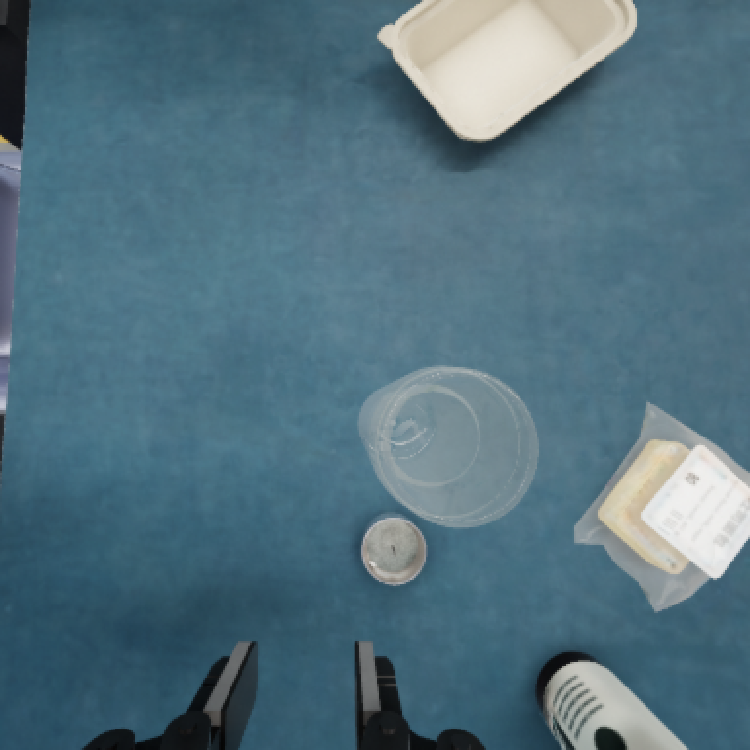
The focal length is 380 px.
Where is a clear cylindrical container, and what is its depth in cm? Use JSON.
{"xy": [430, 446], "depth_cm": 30.1}
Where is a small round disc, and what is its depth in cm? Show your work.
Pixel: (391, 532)
Edges: (393, 511), (393, 583)
Size in pixels = 583 - 511 = 72 px
Real size ≈ 5.5 cm
Distance from the camera = focal length · real size / size in pixels = 380 · 5.5 / 72 = 29.0 cm
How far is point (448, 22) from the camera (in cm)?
33.4
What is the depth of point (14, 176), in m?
0.495
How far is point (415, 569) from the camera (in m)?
0.303
